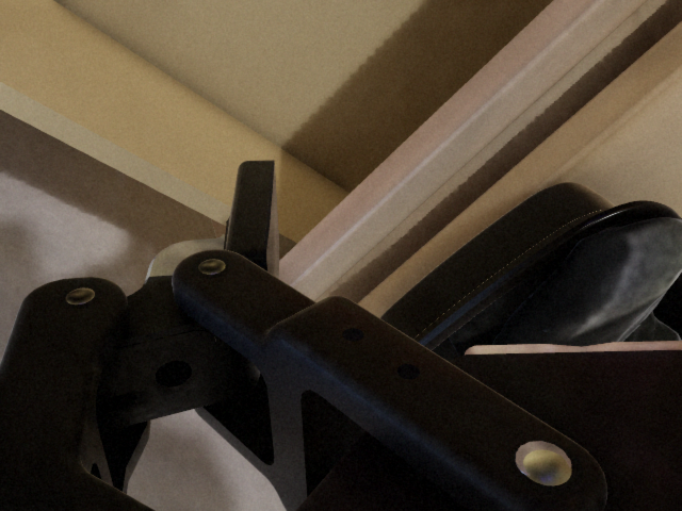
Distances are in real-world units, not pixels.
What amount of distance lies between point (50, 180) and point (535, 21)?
1.159ft

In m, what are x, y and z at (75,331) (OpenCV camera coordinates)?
(-0.035, 0.010, 0.101)

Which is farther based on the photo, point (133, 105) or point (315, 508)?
point (133, 105)

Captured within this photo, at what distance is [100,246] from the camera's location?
0.527m

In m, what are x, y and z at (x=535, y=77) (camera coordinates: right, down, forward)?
(0.080, -0.073, 0.320)

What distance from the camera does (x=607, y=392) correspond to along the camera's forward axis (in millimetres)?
93

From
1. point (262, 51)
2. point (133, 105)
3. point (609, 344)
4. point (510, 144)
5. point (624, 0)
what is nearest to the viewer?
point (609, 344)

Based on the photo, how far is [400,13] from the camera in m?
0.465

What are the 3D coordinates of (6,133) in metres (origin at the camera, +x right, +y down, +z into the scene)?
(-0.227, -0.083, 0.530)

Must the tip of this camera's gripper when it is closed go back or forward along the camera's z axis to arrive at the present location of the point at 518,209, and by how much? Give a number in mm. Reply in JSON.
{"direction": "forward", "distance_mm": 138}

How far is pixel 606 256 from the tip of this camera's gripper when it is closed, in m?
0.112

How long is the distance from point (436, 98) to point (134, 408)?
0.436 metres

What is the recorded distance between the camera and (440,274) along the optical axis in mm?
316

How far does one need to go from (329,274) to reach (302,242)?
20 mm

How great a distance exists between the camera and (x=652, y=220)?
26.8 centimetres

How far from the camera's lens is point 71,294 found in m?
0.108

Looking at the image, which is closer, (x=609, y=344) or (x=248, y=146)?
(x=609, y=344)

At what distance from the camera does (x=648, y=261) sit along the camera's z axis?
0.867 ft

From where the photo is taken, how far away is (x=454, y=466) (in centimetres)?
7.6

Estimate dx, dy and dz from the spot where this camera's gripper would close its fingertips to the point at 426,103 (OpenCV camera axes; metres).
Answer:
(0.028, -0.082, 0.350)

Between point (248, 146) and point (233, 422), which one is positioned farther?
point (248, 146)

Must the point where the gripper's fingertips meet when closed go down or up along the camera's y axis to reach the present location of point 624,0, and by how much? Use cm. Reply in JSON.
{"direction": "up", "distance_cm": 8.2}

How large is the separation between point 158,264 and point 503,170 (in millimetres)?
259

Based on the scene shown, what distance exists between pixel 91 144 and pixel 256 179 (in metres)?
0.216

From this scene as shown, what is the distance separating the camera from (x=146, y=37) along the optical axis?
425 mm

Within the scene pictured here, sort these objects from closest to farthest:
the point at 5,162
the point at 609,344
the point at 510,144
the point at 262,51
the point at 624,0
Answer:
1. the point at 609,344
2. the point at 624,0
3. the point at 510,144
4. the point at 262,51
5. the point at 5,162

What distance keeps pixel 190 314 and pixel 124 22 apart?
34.6 centimetres
